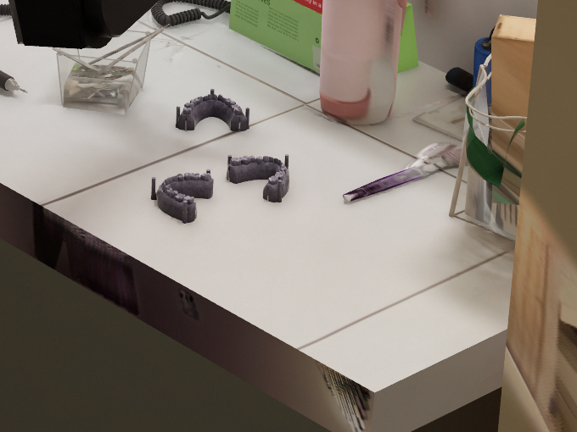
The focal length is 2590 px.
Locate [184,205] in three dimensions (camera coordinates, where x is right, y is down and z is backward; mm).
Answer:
(-112, -11, -2784)

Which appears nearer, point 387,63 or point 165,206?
point 165,206

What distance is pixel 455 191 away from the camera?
2816 millimetres

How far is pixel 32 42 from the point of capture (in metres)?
2.441

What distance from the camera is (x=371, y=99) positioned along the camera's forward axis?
301.2cm

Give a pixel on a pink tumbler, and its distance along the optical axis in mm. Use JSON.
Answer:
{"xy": [375, 44], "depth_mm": 2978}

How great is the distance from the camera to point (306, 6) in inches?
123.49

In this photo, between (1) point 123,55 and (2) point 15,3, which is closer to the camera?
(2) point 15,3

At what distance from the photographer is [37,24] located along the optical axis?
7.964 ft

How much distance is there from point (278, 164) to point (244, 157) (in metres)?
0.039

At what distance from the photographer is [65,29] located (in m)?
2.418

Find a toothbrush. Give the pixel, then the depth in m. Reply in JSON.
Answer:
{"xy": [417, 174], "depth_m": 2.906}

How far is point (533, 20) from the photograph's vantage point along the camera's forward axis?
2688mm

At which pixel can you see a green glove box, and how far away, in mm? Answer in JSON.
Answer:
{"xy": [276, 14], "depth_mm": 3182}

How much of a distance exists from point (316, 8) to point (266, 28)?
0.104m

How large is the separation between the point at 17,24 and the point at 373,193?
0.571 m

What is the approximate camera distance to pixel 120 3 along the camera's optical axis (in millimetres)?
2436

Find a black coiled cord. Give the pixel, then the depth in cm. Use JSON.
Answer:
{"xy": [169, 19], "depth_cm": 324.9}

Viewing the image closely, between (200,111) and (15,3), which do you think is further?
(200,111)

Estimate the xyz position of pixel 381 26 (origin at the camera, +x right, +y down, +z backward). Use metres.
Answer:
(0.106, -0.217, -2.971)

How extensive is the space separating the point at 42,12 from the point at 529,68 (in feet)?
1.755

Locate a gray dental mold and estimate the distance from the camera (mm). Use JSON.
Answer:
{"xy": [231, 111], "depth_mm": 3006}
